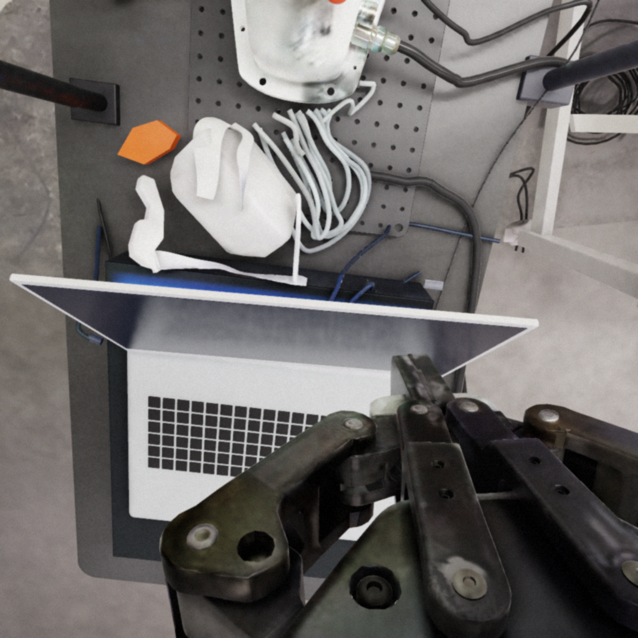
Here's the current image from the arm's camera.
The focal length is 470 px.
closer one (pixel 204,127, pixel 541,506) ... Pixel 541,506
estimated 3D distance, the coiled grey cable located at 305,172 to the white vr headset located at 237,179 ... 10.6 centimeters
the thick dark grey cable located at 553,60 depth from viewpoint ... 57.3 centimeters
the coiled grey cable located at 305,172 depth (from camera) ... 60.2 centimeters
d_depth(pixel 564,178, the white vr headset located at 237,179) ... 92.1 centimeters
